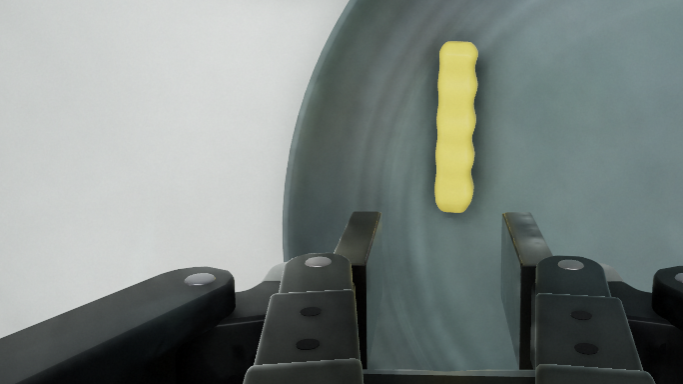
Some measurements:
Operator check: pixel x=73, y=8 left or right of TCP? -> left
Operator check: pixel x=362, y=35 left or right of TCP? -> left
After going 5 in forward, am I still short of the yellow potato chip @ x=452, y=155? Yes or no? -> No.
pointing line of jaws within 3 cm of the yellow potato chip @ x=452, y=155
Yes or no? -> Yes.
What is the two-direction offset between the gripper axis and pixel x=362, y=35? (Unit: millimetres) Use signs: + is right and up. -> (-22, 51)
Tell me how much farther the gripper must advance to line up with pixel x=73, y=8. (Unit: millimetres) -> 83
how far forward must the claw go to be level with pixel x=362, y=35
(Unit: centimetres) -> 4.2
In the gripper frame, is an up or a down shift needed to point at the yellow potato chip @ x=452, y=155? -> up
